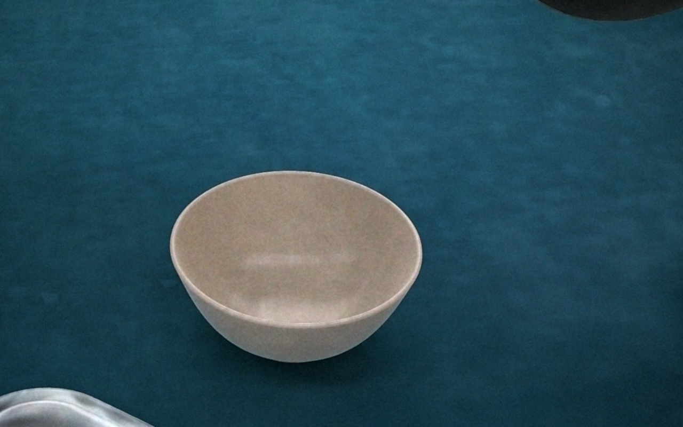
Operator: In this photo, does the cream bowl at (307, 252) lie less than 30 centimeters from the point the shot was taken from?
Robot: no
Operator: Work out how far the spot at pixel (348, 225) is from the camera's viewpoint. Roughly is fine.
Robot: Close to 66 centimeters.
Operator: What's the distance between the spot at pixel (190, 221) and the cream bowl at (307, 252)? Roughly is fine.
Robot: Best guess: 7 centimeters.
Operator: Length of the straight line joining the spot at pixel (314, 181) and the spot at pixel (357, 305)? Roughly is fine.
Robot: That's roughly 7 centimeters.
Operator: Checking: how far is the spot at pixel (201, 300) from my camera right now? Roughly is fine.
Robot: Estimated at 58 centimeters.
